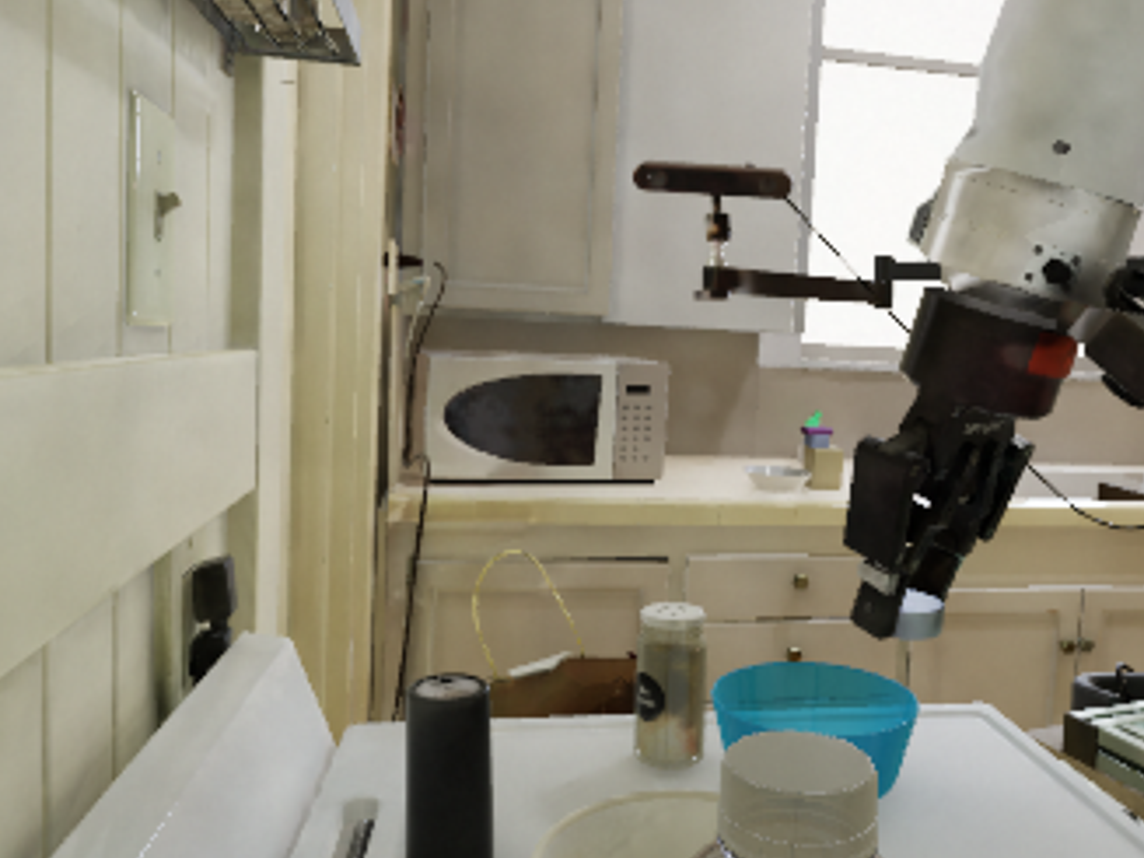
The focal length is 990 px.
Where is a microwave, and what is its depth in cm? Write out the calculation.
Pixel: (509, 429)
Endpoints: (412, 418), (663, 418)
Size in the image = 663 − 412 = 251 px
Real size ≈ 49.8 cm
Depth = focal length × real size ÷ size in the image = 990 × 49.8 ÷ 251 = 196.4 cm
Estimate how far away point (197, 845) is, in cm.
41.4
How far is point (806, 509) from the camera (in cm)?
189.0
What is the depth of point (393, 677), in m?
1.782
